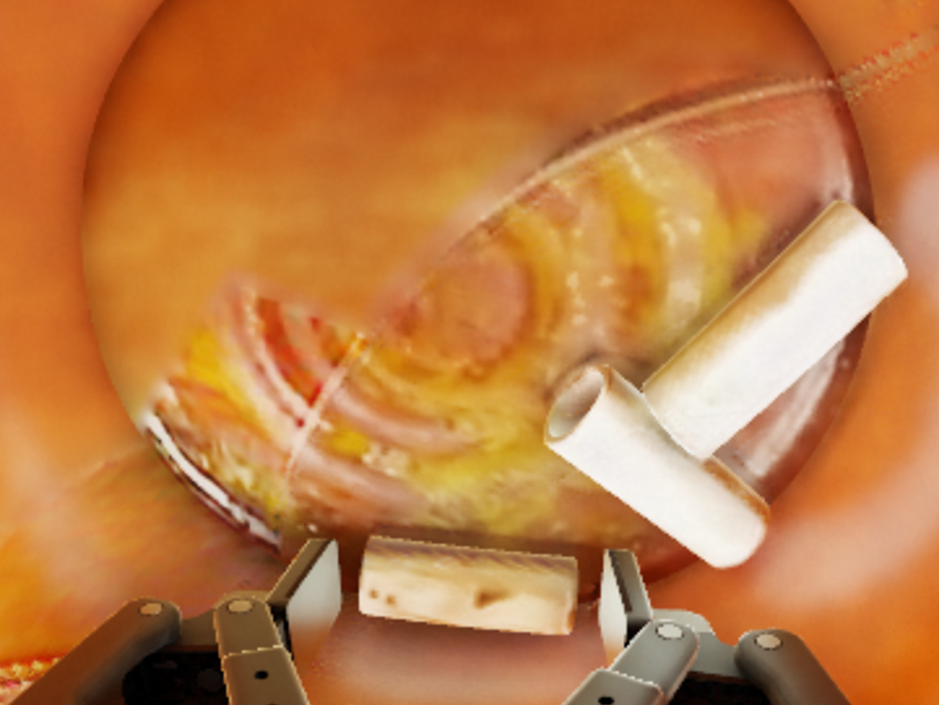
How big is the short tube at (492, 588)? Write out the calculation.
Actual size ≈ 5.7 cm
Endpoints: (360, 574), (576, 598)
Size in the image = √((576 − 360)² + (598 − 574)²) = 217 px
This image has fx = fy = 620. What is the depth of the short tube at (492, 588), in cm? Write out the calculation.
Distance from the camera = focal length × actual size ÷ size in the image = 620 × 5.7 ÷ 217 = 16.3 cm
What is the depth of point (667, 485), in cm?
13.4
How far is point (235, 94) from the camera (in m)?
0.11
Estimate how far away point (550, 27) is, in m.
0.10
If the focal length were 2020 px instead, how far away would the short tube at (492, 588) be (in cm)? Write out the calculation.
Distance from the camera = focal length × actual size ÷ size in the image = 2020 × 5.7 ÷ 217 = 53.1 cm
